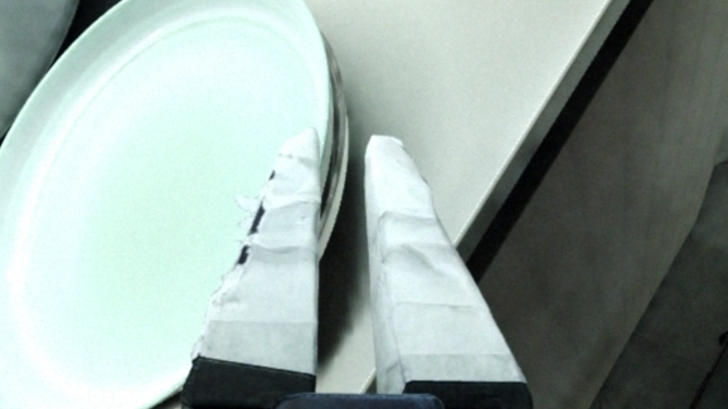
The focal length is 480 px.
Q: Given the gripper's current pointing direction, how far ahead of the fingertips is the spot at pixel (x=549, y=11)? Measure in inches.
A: Around 2.5 in to go.
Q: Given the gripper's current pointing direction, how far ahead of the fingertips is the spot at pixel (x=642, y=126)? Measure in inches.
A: Around 4.7 in to go.
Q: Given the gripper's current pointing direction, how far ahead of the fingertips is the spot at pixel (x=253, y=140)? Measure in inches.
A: Around 2.1 in to go.
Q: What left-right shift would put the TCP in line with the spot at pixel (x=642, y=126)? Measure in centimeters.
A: It's 17.4 cm right.
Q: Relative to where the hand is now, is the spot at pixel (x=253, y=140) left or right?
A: Left, no doubt.
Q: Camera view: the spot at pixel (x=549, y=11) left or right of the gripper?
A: right
